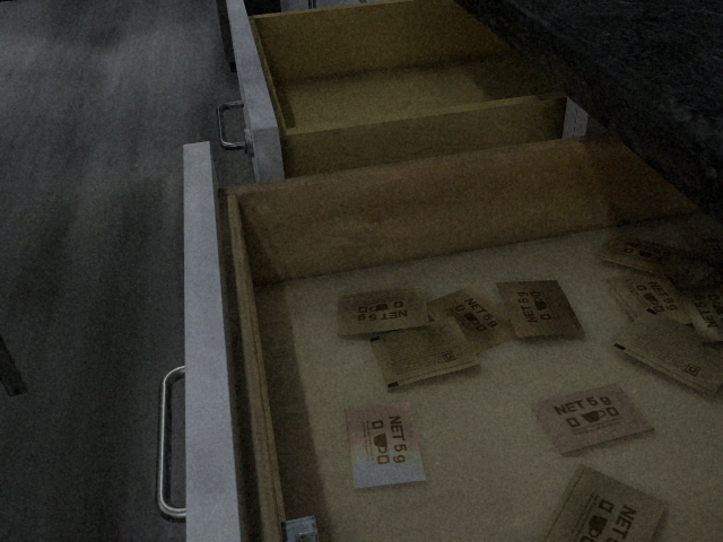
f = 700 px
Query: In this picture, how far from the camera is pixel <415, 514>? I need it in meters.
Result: ~0.362 m
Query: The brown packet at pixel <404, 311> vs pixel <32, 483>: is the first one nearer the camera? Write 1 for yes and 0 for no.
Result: 1
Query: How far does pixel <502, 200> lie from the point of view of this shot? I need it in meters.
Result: ~0.529 m
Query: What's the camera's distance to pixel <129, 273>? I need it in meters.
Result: ~1.802 m
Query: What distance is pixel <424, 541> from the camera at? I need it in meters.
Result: ~0.350 m
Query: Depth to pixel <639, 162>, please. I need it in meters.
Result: ~0.535 m
